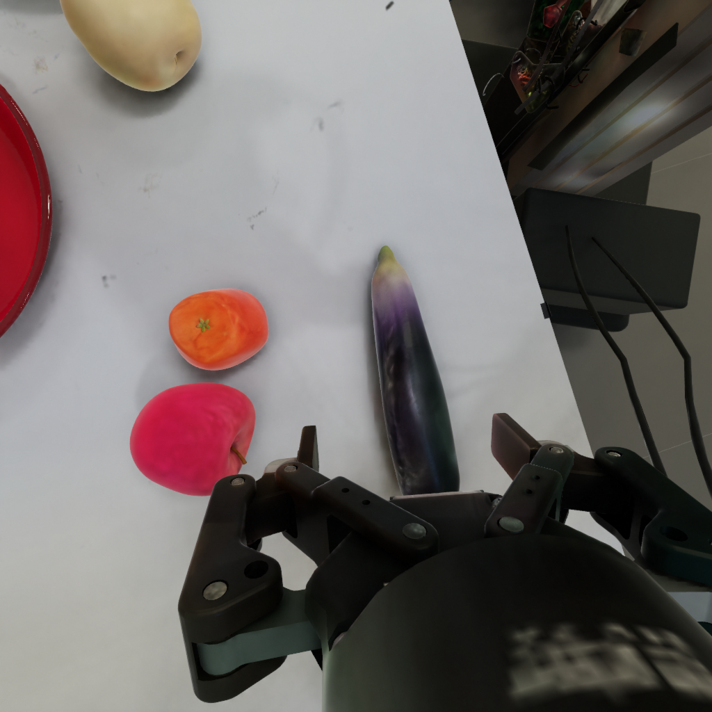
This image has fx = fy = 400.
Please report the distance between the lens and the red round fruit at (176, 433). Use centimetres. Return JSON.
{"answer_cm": 22.7}
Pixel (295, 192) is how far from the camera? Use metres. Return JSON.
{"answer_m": 0.308}
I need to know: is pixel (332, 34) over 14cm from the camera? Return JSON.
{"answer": true}
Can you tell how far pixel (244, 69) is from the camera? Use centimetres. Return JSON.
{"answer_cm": 30.4}
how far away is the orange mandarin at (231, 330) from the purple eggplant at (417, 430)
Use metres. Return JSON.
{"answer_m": 0.142}
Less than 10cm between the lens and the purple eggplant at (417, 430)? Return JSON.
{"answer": false}
